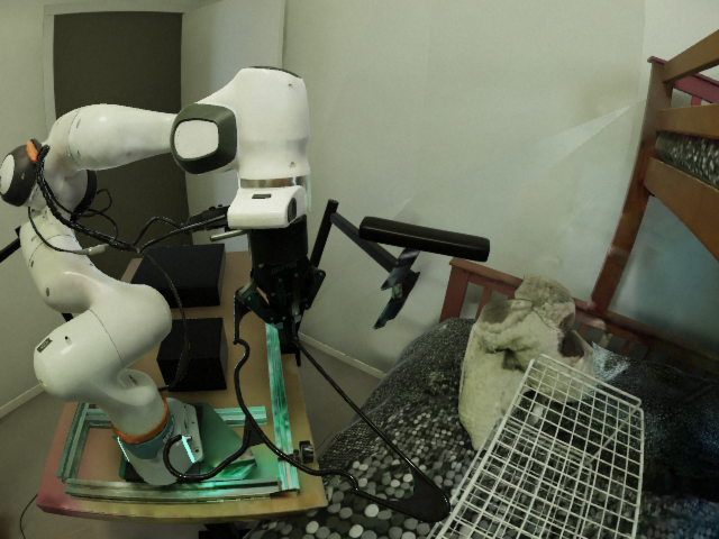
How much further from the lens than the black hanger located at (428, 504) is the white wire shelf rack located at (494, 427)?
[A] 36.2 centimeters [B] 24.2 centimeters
[A]
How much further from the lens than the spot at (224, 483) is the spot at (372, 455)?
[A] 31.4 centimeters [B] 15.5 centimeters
[B]
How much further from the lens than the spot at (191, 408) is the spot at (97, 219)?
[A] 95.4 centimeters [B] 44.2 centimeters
[A]
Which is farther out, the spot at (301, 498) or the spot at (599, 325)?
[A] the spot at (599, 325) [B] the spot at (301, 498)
[A]
